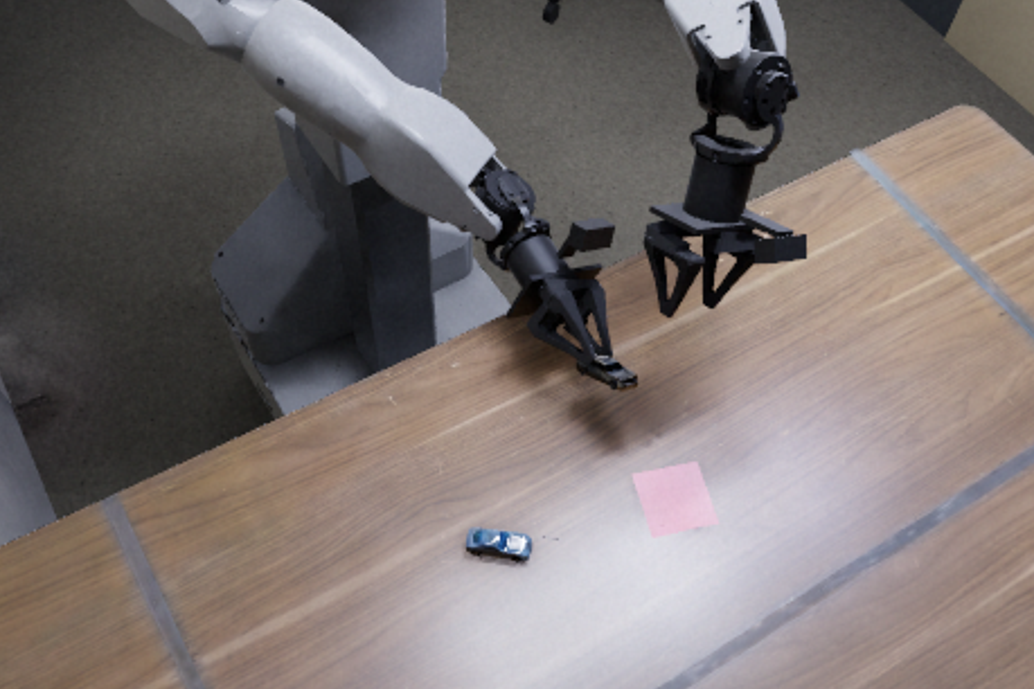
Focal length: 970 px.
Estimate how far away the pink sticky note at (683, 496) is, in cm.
108.6
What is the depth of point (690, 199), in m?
0.909
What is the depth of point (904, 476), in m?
1.077
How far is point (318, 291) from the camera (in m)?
1.781
